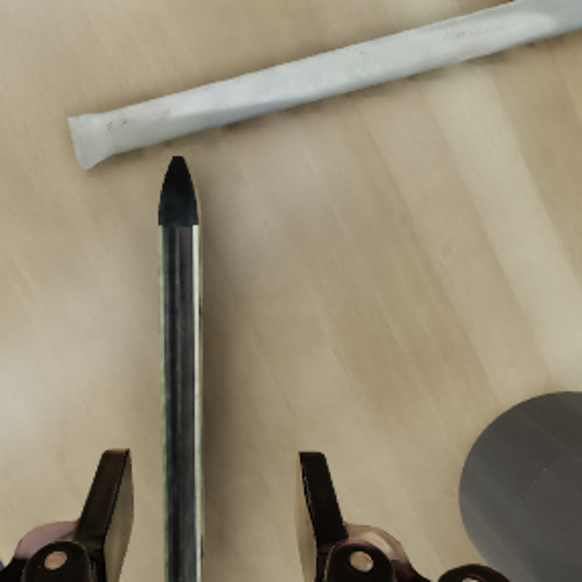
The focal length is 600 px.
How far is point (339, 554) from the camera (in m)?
0.114
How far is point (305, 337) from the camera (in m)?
0.264
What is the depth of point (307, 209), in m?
0.256
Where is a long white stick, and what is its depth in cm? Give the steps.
Pixel: (461, 37)
Opposite edges: (374, 40), (385, 82)
Size in pixels = √((385 − 374)² + (82 − 40)²) = 43 px
Actual size ≈ 1.6 cm
Distance from the camera = focal length × actual size / size in pixels = 600 × 1.6 / 43 = 22.3 cm
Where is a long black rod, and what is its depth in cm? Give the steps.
Pixel: (179, 177)
Opposite edges: (160, 370), (202, 369)
Size in pixels = √((202 − 160)² + (370 − 369)²) = 42 px
Actual size ≈ 1.5 cm
Distance from the camera = focal length × actual size / size in pixels = 600 × 1.5 / 42 = 21.4 cm
